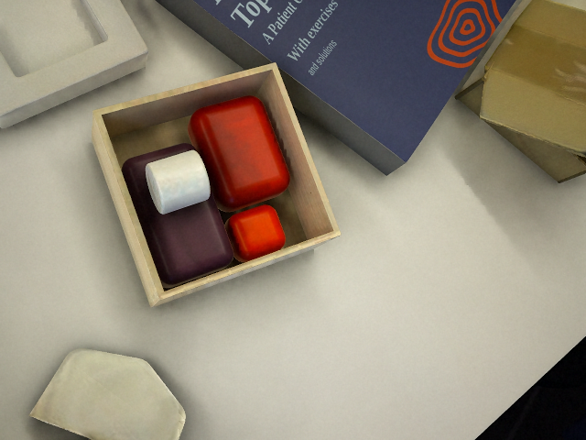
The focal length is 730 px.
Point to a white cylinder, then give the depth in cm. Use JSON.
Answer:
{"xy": [189, 174], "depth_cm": 46.3}

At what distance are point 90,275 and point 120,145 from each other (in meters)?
0.10

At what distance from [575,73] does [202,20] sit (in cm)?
28.6

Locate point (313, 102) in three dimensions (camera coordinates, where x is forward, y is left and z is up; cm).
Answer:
(54.9, -1.6, 8.9)

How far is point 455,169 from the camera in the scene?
0.60 metres

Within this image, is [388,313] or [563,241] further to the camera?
[563,241]

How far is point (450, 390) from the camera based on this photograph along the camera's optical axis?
56.6 cm

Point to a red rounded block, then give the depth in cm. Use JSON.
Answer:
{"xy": [232, 165], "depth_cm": 50.8}

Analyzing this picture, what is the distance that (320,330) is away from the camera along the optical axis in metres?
0.55

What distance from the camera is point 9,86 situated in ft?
1.60

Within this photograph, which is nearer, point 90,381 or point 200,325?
point 90,381

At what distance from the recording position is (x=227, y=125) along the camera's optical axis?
0.51 metres

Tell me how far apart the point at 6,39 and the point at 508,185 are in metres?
0.41

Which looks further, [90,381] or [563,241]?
[563,241]

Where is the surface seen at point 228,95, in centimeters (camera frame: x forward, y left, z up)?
(53.1, 4.7, 9.1)

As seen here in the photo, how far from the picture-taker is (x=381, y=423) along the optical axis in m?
0.55

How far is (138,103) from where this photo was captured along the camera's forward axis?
476mm

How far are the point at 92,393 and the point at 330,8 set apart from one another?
32.6 cm

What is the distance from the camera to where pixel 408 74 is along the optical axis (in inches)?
22.07
